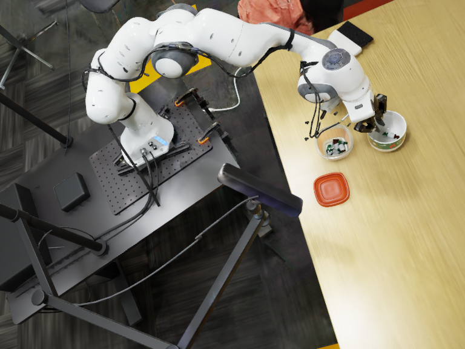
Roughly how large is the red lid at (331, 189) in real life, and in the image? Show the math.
True size ≈ 11.3 cm
Edges: (314, 195), (348, 184)
Size in pixels = √((348 − 314)² + (195 − 184)²) = 36 px
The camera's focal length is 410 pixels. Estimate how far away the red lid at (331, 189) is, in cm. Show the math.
Depth = focal length × true size ÷ size in pixels = 410 × 11.3 ÷ 36 = 128.7 cm
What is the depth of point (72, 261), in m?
1.537
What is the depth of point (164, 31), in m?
1.037
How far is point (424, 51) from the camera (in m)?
1.466
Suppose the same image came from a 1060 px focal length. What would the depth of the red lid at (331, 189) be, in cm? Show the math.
Depth = focal length × true size ÷ size in pixels = 1060 × 11.3 ÷ 36 = 332.7 cm
